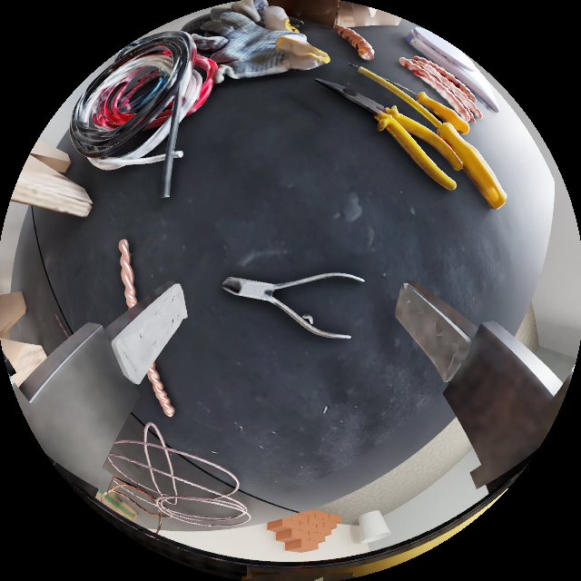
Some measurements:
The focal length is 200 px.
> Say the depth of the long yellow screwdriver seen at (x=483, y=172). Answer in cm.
About 11.7 centimeters from the camera.
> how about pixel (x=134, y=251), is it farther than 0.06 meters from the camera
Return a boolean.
True
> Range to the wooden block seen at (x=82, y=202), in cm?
Its depth is about 12.1 centimeters.
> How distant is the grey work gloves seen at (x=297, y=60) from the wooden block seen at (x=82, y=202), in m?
The distance is about 0.275 meters.
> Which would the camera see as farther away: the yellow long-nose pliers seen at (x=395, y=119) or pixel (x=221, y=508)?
Pixel (x=221, y=508) lies farther out.
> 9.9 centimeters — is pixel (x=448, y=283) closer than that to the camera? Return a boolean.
False
